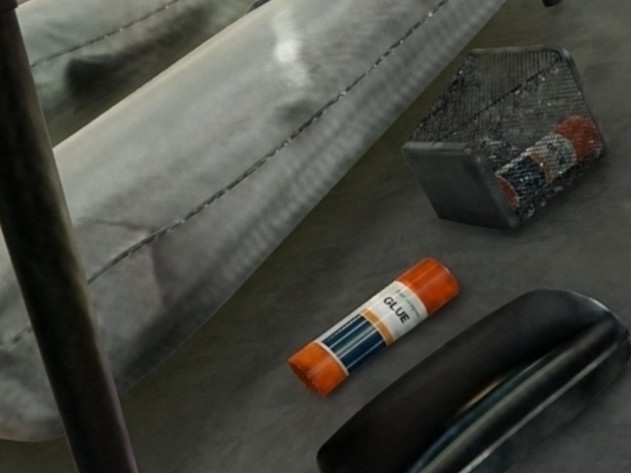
<question>Looking at the picture, what's the actual width of the black mesh container seen at (461,168)?
(a) 231 millimeters
(b) 133 millimeters
(c) 403 millimeters
(d) 76 millimeters</question>
<answer>b</answer>
<question>Let me check the distance from the black mesh container seen at (461,168) to the grey cushion seen at (220,153).
(a) 76 millimeters
(b) 158 millimeters</question>
<answer>b</answer>
<question>Estimate the distance from the camera to the black mesh container seen at (461,168).
(a) 348 millimeters
(b) 593 millimeters</question>
<answer>b</answer>
<question>Depth reading at the glue stick seen at (385,314)?
(a) 792 millimeters
(b) 530 millimeters</question>
<answer>b</answer>
